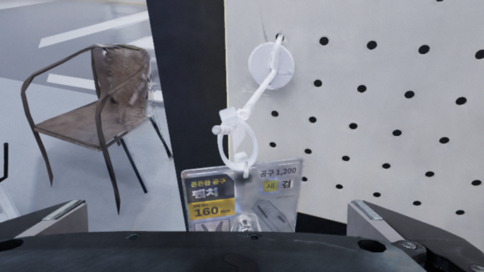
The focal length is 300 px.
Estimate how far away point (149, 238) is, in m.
0.060
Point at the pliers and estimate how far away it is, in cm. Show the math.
Location: (258, 192)
Opposite edges: (197, 168), (303, 170)
Size in the image = √((303 - 197)² + (170 - 168)²) = 106 px
Real size ≈ 6.2 cm
Distance = focal length × real size / size in the image = 300 × 6.2 / 106 = 17.5 cm
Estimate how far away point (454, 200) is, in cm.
22.0
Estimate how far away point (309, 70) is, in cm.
20.6
